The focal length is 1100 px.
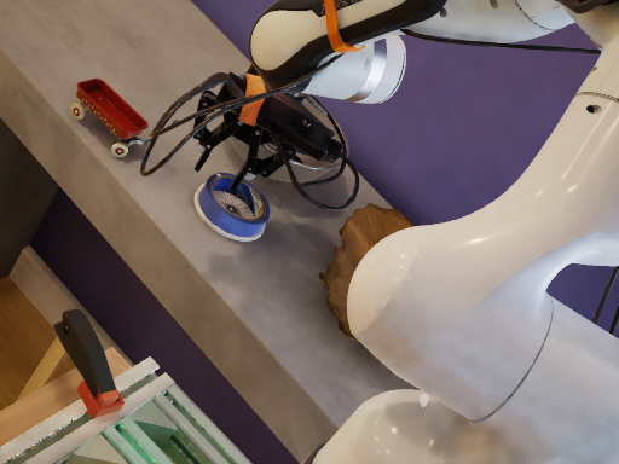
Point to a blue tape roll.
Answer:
(208,208)

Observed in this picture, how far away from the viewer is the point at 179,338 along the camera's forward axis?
80.37 inches

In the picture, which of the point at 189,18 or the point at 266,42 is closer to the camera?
the point at 266,42

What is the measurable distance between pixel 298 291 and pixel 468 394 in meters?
0.662

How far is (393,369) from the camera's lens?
2.588 ft

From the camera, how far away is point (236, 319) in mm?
1330

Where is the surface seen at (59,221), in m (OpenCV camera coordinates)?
(-0.486, -0.020, 2.141)

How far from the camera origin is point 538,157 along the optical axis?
81.2 centimetres

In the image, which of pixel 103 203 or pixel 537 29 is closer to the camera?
pixel 537 29

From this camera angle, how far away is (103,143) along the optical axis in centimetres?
142.8

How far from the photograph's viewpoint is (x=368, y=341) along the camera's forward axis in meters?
0.780

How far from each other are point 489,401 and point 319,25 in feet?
1.576

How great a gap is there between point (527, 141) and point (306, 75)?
1.757 ft

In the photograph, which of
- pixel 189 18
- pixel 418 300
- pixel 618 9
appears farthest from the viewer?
pixel 189 18

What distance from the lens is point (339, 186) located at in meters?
1.655

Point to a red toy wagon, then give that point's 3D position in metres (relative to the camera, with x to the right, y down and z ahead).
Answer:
(129,120), at (-0.236, -0.147, 1.444)

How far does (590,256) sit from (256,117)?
22.09 inches

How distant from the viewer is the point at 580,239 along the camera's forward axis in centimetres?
76.3

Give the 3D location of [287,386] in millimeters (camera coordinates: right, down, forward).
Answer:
(-27, 183, 1308)
